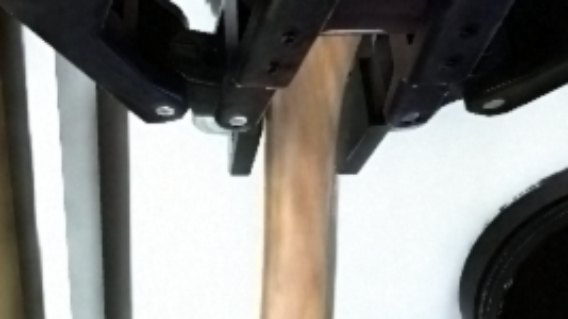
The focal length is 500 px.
Ranking the surface at x=315, y=317 and the wooden utensil @ x=305, y=115 by depth, the farther comes out as the surface at x=315, y=317.
The real-world distance between the wooden utensil @ x=305, y=115 and the surface at x=124, y=173 is approximately 0.088 m.
Weighing the surface at x=96, y=120 against the surface at x=5, y=177 for camera distance, the nearer is the surface at x=5, y=177.
In camera coordinates, the surface at x=124, y=173 has a depth of 0.195 m.
Between the surface at x=5, y=177 and the surface at x=122, y=190, the distance is 0.066 m.
From where the picture was taken, the surface at x=207, y=88 is about 0.121 m away.
